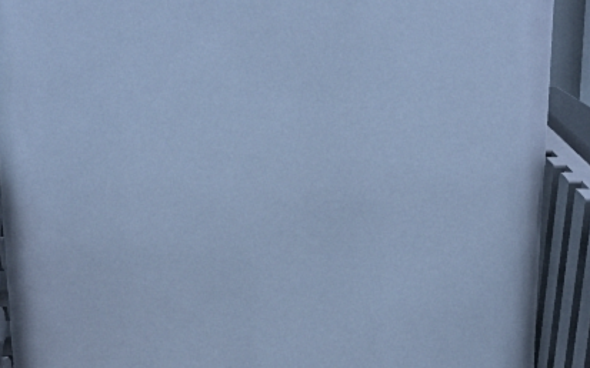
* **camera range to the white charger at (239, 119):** 8 centimetres.
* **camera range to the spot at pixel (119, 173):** 8 centimetres.
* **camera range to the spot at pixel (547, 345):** 8 centimetres.
